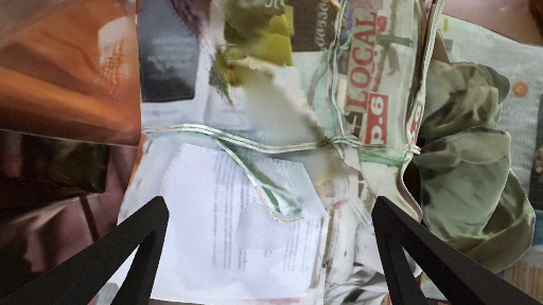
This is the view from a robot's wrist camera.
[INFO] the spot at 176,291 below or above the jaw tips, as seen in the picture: below
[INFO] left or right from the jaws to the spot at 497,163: right
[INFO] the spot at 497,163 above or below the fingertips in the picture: above
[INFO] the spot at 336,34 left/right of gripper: right
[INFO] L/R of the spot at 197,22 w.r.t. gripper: left
